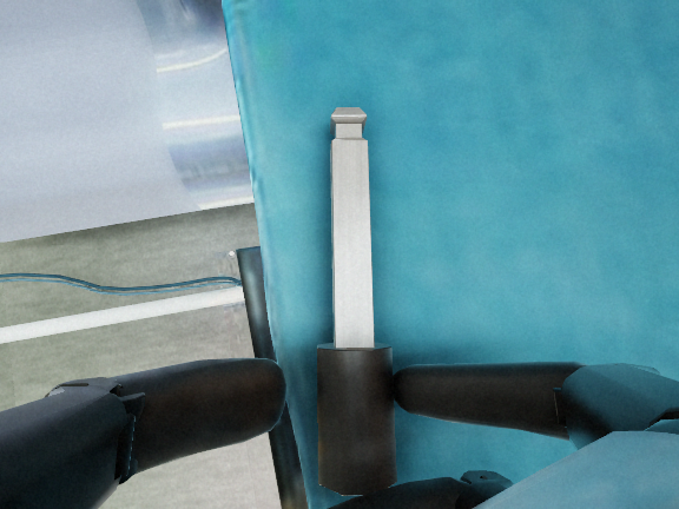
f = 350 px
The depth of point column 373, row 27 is 11.1 cm.
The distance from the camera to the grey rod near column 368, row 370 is 8.4 cm.
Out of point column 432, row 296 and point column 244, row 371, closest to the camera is point column 244, row 371.
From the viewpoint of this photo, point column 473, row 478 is 7.0 cm away.
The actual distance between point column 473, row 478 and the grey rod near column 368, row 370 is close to 2.9 cm.
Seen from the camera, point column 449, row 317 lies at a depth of 10.6 cm.
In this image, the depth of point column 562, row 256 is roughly 10.9 cm.
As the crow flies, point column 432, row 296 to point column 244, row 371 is 5.7 cm.
